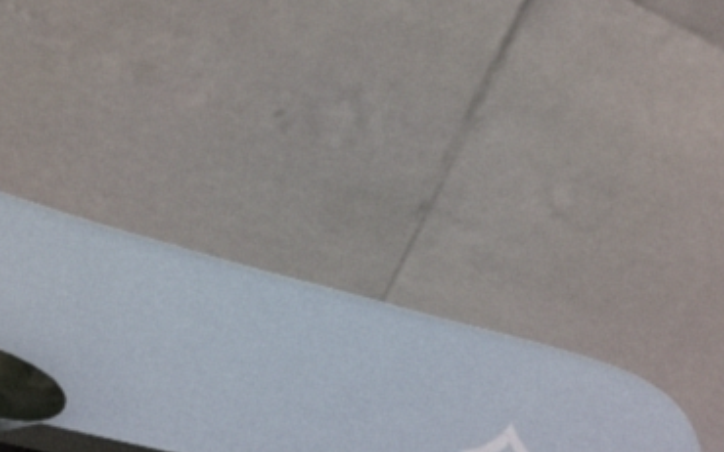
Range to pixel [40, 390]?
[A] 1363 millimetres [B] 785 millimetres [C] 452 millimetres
B
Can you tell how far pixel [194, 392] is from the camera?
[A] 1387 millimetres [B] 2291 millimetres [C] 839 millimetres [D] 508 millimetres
C
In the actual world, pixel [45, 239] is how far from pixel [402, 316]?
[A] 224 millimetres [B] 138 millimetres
B
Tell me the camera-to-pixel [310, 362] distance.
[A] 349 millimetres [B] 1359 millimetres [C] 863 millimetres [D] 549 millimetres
C
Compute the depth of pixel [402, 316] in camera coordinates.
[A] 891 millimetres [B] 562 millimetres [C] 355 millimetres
A
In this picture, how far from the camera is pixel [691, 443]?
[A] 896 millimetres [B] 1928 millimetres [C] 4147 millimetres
A
